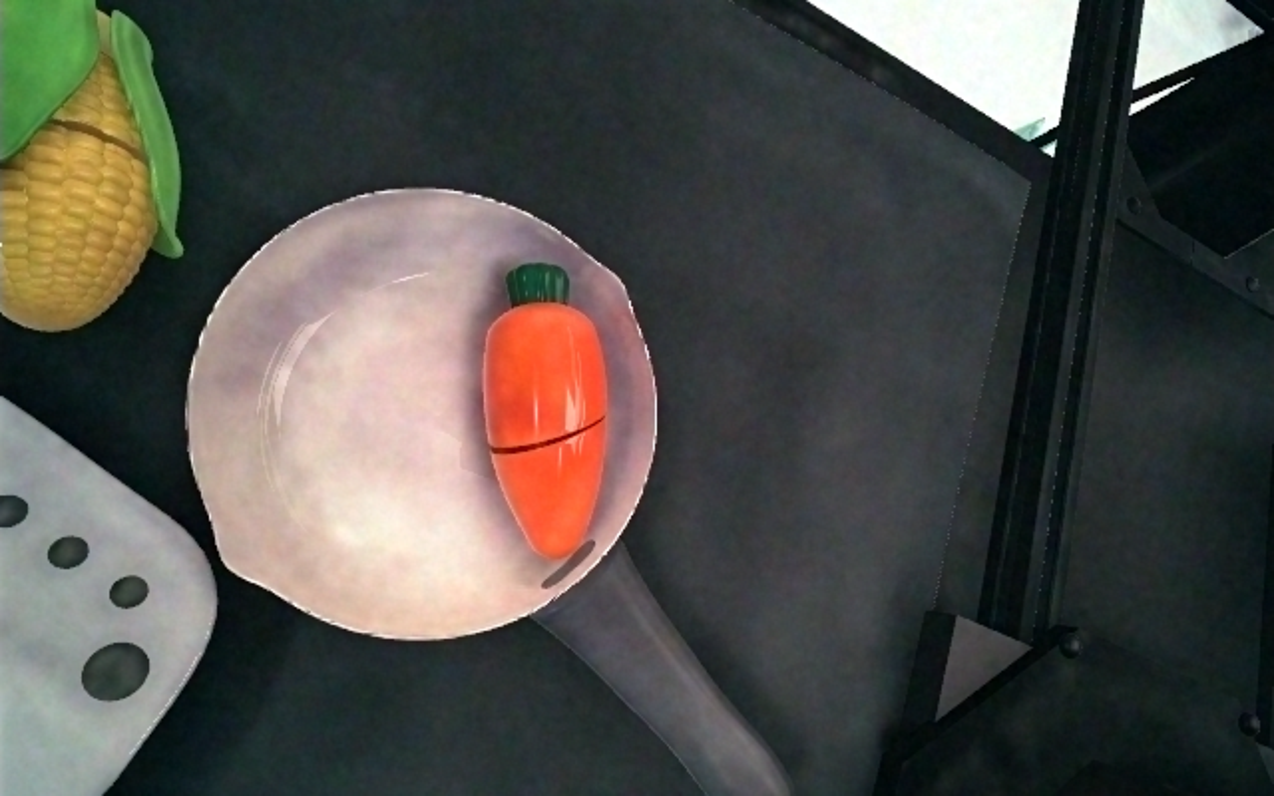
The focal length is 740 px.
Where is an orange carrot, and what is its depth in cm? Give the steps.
Position in the image: (536, 337)
Edges: (484, 355), (603, 355)
Apparent size = 603 − 484 = 119 px
True size ≈ 3.3 cm
Distance = focal length × true size ÷ apparent size = 740 × 3.3 ÷ 119 = 20.5 cm
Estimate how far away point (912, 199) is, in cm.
30.0
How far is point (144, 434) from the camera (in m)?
0.190
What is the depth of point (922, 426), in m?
0.284
